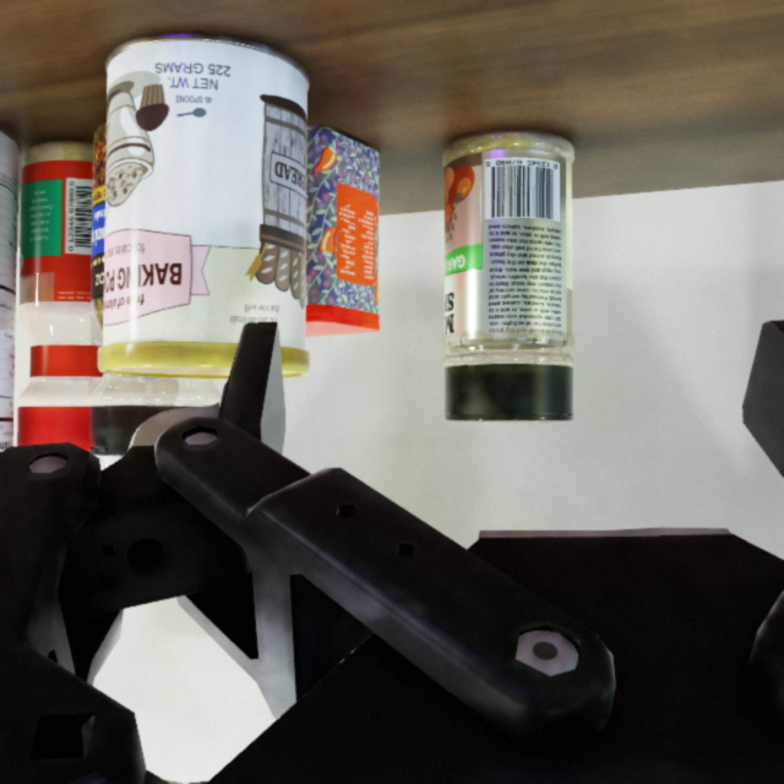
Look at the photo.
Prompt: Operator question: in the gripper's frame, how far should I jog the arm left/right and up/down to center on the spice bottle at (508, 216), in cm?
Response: Right: 2.9 centimeters; down: 3.0 centimeters.

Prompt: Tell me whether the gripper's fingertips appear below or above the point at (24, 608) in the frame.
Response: Above.

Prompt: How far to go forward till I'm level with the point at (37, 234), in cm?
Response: 20.0 centimeters.

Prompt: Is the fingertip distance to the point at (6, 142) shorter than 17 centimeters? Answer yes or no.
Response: No.

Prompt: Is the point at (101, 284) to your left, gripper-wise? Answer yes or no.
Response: Yes.

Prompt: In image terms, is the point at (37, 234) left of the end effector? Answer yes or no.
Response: Yes.

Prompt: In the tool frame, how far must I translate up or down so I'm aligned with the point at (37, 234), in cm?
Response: Down: 4.2 centimeters.

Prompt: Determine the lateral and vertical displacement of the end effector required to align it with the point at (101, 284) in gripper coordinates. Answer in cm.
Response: Left: 13.0 centimeters; down: 5.0 centimeters.

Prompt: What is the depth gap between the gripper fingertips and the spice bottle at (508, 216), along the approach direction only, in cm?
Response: 18.1 centimeters.

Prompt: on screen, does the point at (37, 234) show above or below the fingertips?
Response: Above.

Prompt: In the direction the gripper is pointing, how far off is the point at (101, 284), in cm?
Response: 16.2 centimeters.

